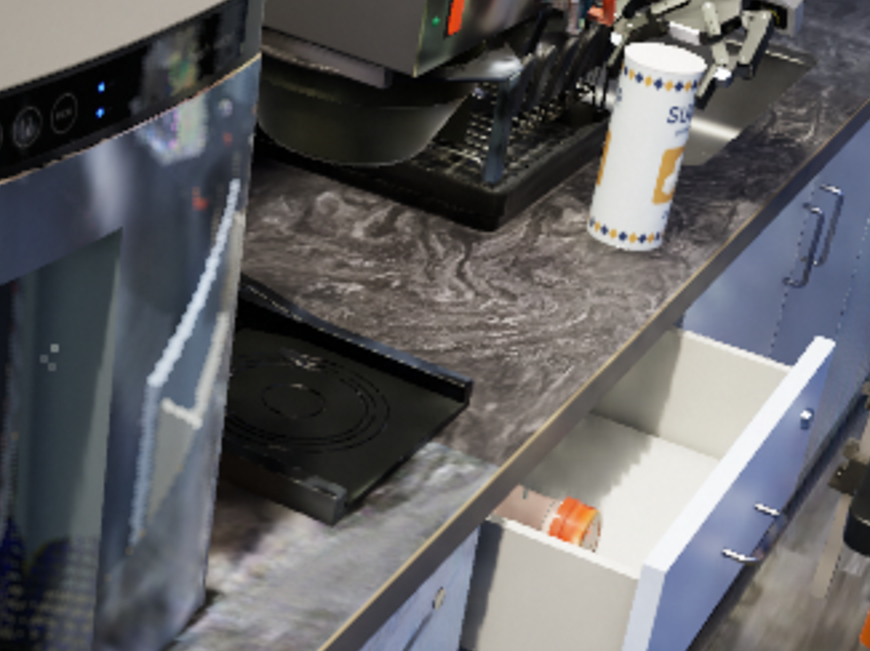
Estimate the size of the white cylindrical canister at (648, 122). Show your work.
True size ≈ 19.1 cm
Opposite edges: (618, 247), (668, 45)
Size in the image = √((668 − 618)² + (247 − 45)²) = 208 px
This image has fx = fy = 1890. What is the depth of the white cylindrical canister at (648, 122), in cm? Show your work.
Distance = focal length × true size ÷ size in the image = 1890 × 19.1 ÷ 208 = 173.6 cm
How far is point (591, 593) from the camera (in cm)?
147.7
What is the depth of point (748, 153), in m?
2.081
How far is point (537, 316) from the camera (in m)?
1.655
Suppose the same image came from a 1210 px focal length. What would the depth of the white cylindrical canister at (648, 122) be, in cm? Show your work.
Distance = focal length × true size ÷ size in the image = 1210 × 19.1 ÷ 208 = 111.1 cm
